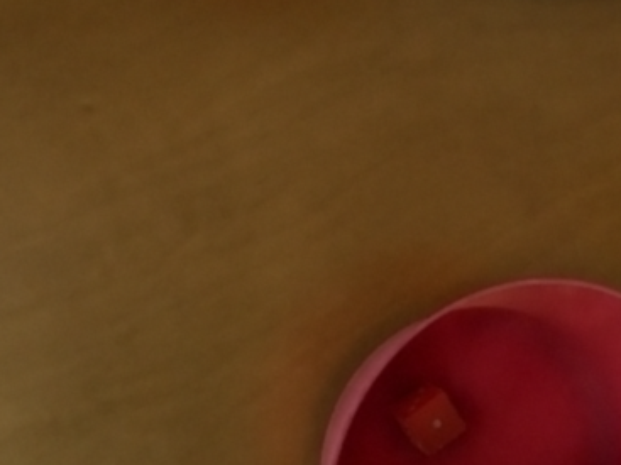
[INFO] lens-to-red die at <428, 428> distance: 0.241 m
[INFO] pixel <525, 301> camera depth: 0.240 m
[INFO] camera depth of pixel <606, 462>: 0.270 m
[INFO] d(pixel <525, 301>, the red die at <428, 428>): 0.046 m
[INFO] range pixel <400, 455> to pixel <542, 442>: 0.049 m
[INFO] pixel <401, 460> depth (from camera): 0.256 m
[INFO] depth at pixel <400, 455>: 0.255 m
